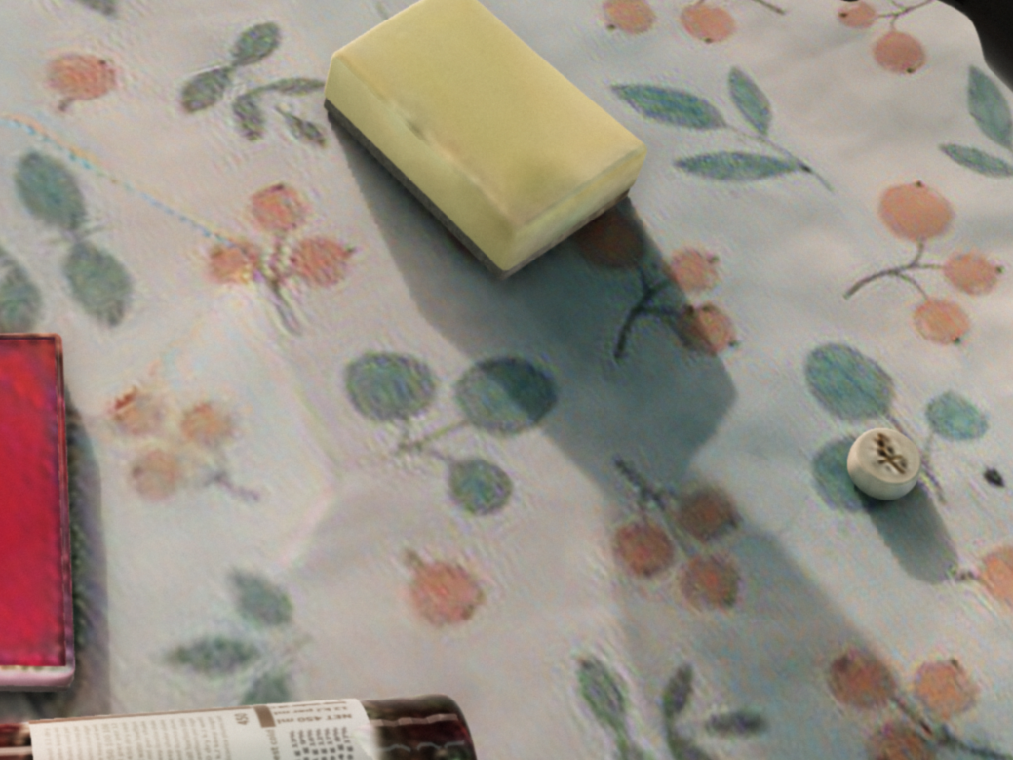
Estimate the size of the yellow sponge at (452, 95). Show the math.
Real size ≈ 10.3 cm
Edges: (380, 23), (584, 225)
Size in pixels = √((584 − 380)² + (225 − 23)²) = 287 px
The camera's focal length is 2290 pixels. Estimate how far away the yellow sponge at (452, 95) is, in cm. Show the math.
Depth = focal length × real size ÷ size in pixels = 2290 × 10.3 ÷ 287 = 82.2 cm
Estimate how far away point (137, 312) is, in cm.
76.9
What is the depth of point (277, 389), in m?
0.762
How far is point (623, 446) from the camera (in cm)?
77.4
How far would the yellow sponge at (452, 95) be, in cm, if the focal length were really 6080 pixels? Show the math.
Depth = focal length × real size ÷ size in pixels = 6080 × 10.3 ÷ 287 = 218.2 cm
